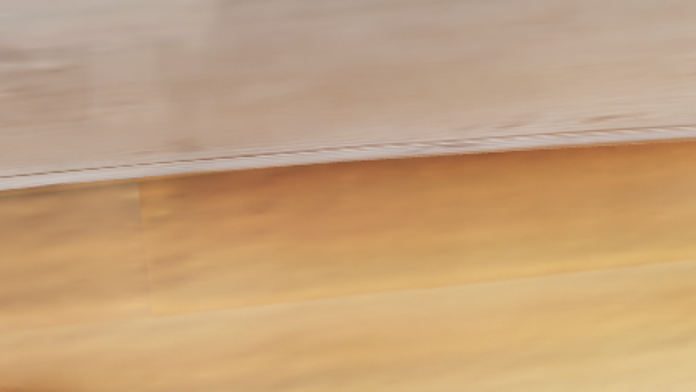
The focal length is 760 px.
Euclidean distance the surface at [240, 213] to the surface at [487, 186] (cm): 3.6
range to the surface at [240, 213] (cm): 11.1
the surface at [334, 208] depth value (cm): 11.5
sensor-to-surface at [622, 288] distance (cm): 12.3
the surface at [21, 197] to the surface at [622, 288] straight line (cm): 9.0
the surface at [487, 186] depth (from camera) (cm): 12.0
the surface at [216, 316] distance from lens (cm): 10.9
